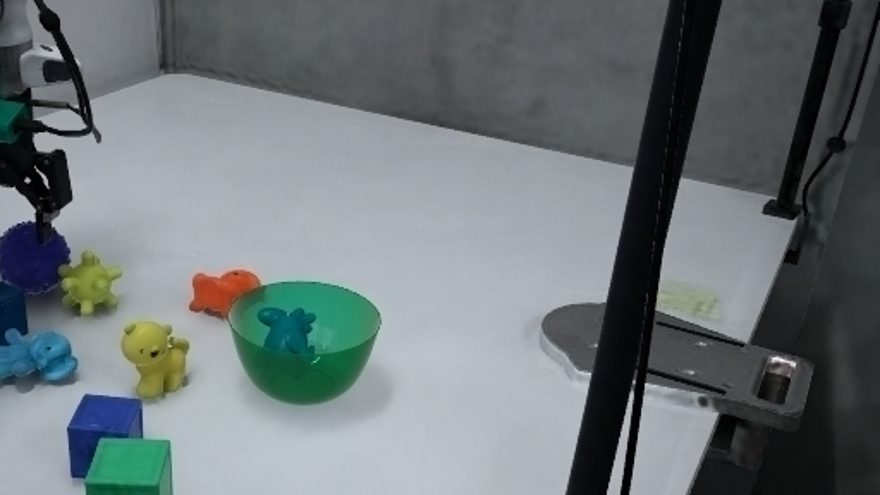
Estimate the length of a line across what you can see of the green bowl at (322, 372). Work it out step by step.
Physical size ≈ 13.5 cm
Edge pixels: (233, 343), (374, 343)
Size in pixels = 374 - 233 = 141 px
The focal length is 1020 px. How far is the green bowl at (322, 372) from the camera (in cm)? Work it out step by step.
Depth = focal length * physical size / size in pixels = 1020 * 13.5 / 141 = 97.7 cm
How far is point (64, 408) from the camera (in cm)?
99.3
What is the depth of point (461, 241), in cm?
138.3
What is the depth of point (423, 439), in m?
0.97
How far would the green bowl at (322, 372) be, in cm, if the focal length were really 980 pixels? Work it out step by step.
Depth = focal length * physical size / size in pixels = 980 * 13.5 / 141 = 93.8 cm
